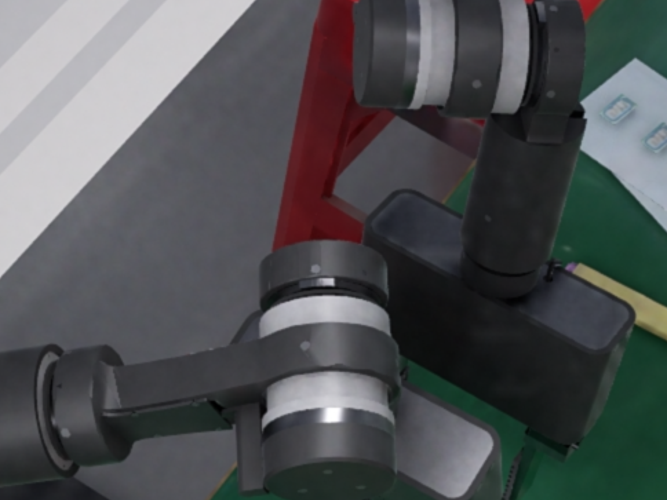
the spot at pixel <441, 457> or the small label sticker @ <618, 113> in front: The spot at pixel <441, 457>
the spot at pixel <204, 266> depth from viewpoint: 2.3 meters
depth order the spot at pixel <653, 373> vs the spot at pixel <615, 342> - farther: The spot at pixel <653, 373>
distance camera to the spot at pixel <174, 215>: 2.4 meters
